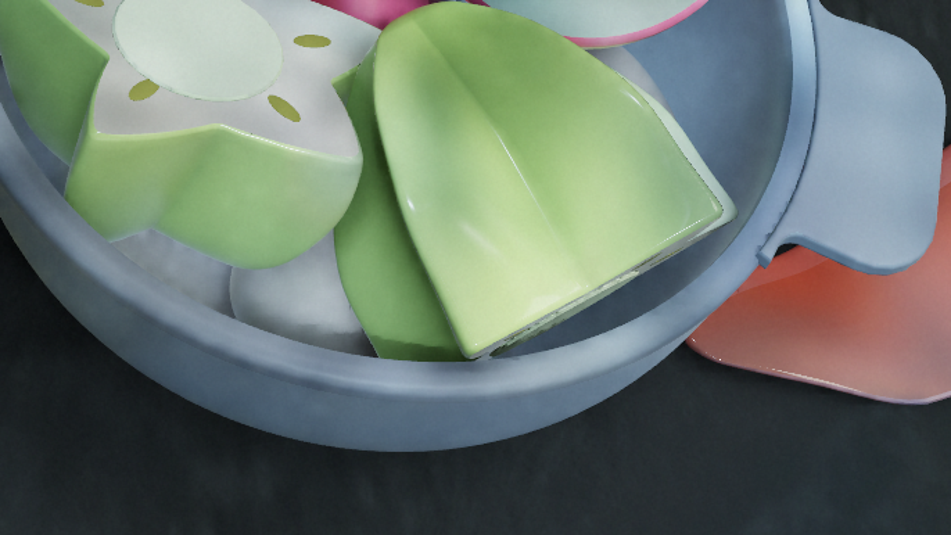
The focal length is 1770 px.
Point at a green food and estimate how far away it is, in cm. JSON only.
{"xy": [452, 250], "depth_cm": 21.2}
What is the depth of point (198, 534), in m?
0.252
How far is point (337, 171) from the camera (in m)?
0.227
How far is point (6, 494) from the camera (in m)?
0.249
